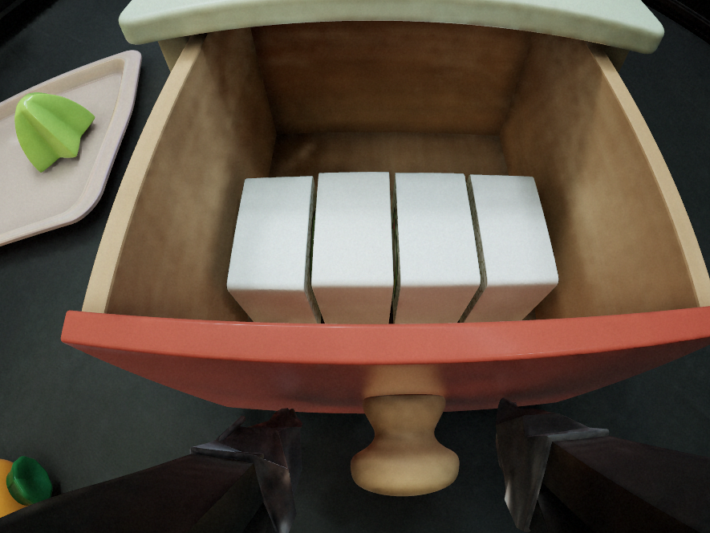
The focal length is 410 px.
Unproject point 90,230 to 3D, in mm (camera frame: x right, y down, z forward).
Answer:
(-136, -17, 178)

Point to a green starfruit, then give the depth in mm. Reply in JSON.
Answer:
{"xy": [38, 127], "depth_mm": 171}

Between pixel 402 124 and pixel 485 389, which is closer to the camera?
pixel 485 389

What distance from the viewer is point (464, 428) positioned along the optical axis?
134mm

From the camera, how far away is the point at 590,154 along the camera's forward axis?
3.68 inches

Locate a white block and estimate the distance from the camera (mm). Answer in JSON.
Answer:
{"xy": [355, 283], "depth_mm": 104}

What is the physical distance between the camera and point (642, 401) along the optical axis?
0.432 feet

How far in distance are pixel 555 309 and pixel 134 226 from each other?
12.0cm

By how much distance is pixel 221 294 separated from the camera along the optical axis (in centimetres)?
11.5

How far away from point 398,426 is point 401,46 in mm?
127

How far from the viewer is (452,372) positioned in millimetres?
57

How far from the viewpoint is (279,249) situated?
108 millimetres

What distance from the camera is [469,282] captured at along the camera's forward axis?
0.103 m

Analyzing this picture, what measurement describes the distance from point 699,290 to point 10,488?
0.710ft

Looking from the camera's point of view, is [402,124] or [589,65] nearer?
[589,65]

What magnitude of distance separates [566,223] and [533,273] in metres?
0.024

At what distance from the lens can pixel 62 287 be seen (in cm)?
16.4

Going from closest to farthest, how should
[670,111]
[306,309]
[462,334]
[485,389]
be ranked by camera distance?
[462,334]
[485,389]
[306,309]
[670,111]

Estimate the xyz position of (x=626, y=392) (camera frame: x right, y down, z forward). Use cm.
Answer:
(11.0, 5.3, 13.4)
